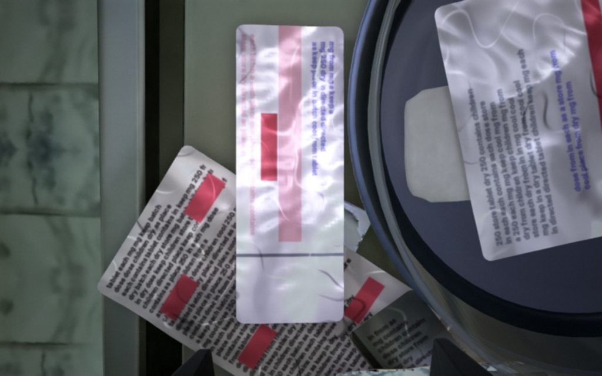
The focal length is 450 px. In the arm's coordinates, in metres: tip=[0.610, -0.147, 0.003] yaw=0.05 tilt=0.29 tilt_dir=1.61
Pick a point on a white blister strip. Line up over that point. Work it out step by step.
White blister strip: pixel (295, 281)
Going straight down, the gripper lands at: (316, 277)
Gap right in the image ~ -0.008 m
Gap up in the image ~ -0.002 m
Image right, in the arm's axes = (cos(yaw), sin(yaw)) = (cos(0.05), sin(0.05)) = (0.999, 0.050)
Image up, in the arm's axes = (-sin(yaw), cos(yaw)) = (-0.050, 0.999)
Move = gap right * image right + gap up * image up = -0.008 * (0.999, 0.050) + (-0.002) * (-0.050, 0.999) = (-0.008, -0.002) m
Target = tip + move = (0.610, -0.147) + (-0.008, -0.002) = (0.602, -0.149) m
Length of the move = sqrt((-0.008)**2 + (-0.002)**2) = 0.008 m
Lined up to begin with (within 0.02 m)? 0.008 < 0.02, so yes
